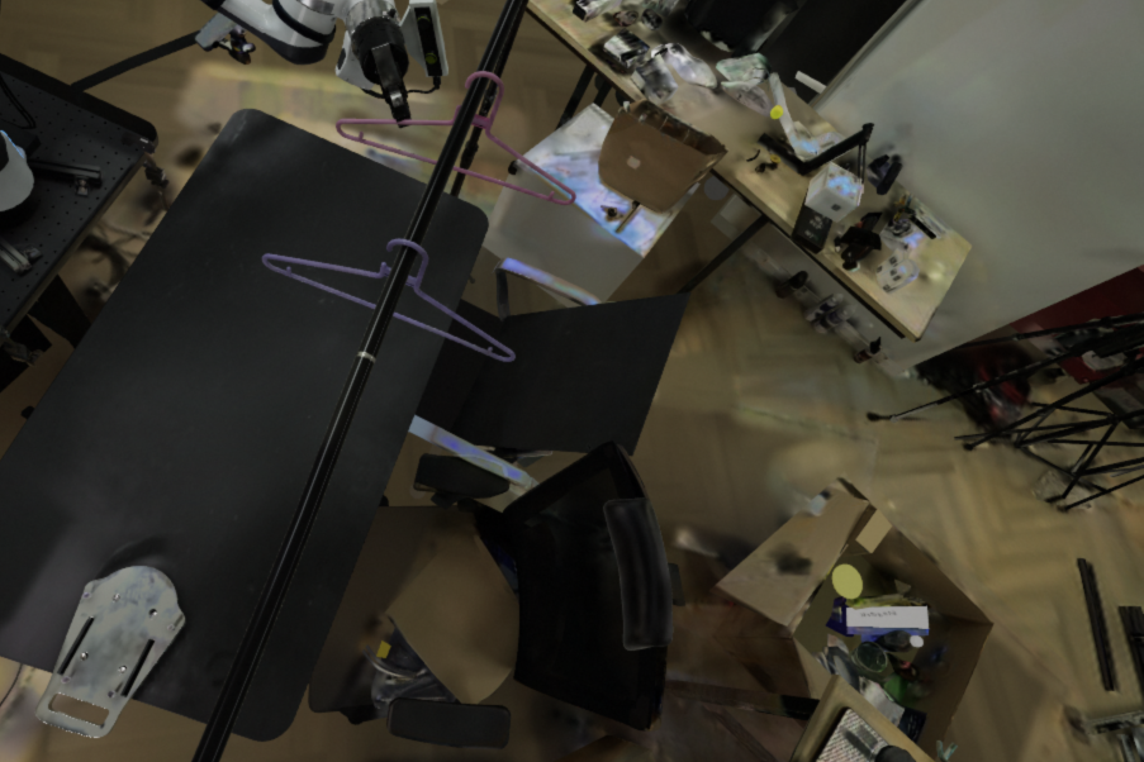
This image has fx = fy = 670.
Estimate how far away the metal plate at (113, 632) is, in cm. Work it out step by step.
True span ~ 16.4 cm
Opposite edges: (67, 632), (154, 668)
Span in pixels = sqrt((154 - 67)**2 + (668 - 632)**2) = 94 px
Depth = focal length * true span / span in pixels = 670 * 16.4 / 94 = 116.9 cm
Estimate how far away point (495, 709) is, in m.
1.436
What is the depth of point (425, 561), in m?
1.719
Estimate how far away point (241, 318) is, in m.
1.487
